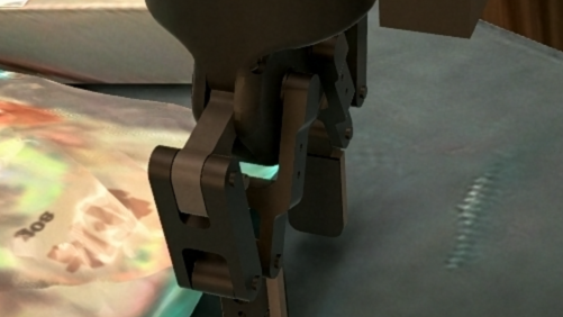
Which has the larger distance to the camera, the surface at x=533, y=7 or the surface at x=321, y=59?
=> the surface at x=533, y=7
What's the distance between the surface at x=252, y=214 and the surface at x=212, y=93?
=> ~5.8 in
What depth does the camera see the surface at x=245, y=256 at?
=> ~16.1 in
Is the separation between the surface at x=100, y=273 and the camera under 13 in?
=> nope
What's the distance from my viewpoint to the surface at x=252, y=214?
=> ~21.6 in
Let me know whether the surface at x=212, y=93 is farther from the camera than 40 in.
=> nope
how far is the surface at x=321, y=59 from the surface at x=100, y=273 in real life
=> ~4.7 in
